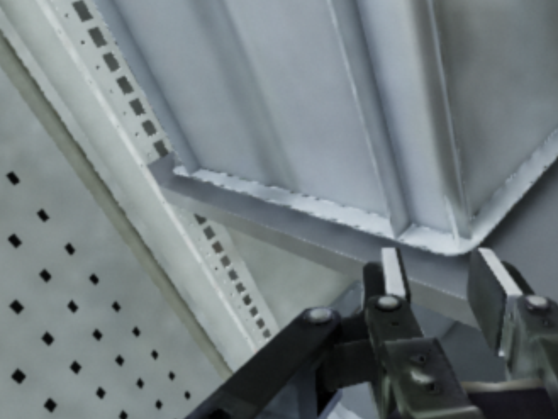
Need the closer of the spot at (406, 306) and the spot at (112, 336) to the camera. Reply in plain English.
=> The spot at (406, 306), it seems.
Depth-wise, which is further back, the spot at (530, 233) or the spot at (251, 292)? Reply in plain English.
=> That would be the spot at (251, 292).
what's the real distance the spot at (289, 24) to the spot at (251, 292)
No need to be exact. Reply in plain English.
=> My estimate is 47 cm.
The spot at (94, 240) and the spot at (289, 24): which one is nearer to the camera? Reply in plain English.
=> That would be the spot at (289, 24).
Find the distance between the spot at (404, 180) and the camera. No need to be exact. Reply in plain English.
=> Its depth is about 28 cm.
